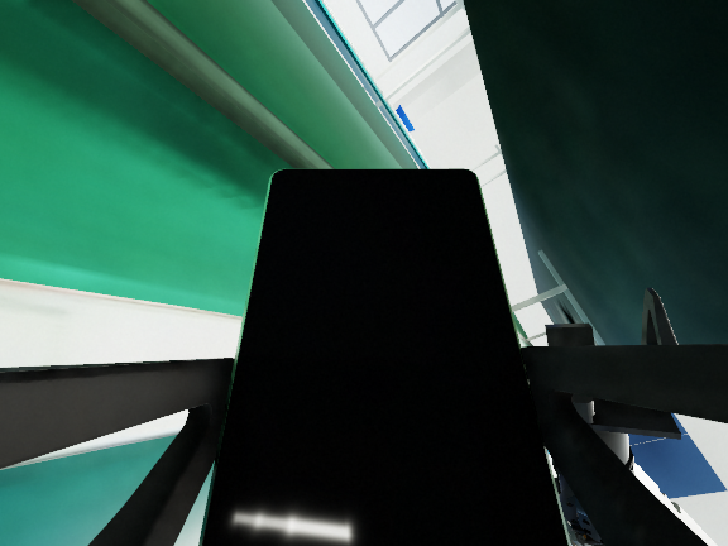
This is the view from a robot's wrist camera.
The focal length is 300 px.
> need distance the spot at pixel [394, 441] to the spot at pixel [527, 125]
[cm]
Approx. 124.1 cm.
> Of the spot at pixel [32, 503] and the spot at pixel [479, 365], which lies nearer to the camera?
The spot at pixel [479, 365].
> Could you estimate how far the spot at pixel [661, 77] is from the camera in cm?
Approx. 41.9 cm.
> How far is the spot at pixel [661, 77] from the spot at pixel [72, 185] in cm?
Approx. 67.3 cm.
> Has the spot at pixel [306, 454] got more than 3 cm of space between it and the camera? (yes/no)
Yes.
> How far away from the viewer does the spot at pixel [72, 185] sit in cm?
Approx. 16.6 cm.
> Who's farther from the camera here, the spot at pixel [394, 441] or the spot at pixel [527, 125]?
The spot at pixel [527, 125].
